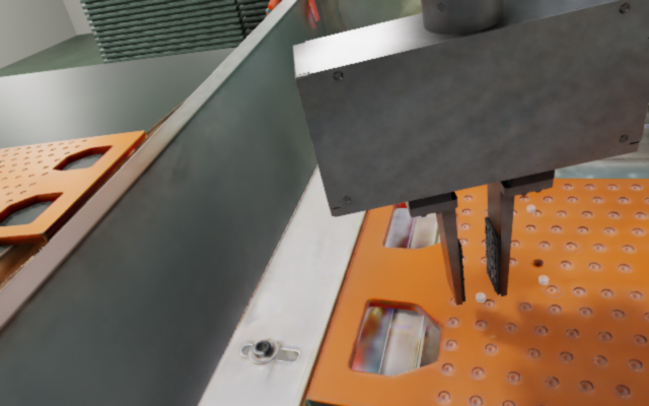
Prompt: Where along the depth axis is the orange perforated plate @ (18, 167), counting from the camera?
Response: 64 centimeters

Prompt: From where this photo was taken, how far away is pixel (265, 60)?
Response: 65 centimeters

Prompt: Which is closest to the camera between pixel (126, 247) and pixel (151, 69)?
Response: Pixel (126, 247)

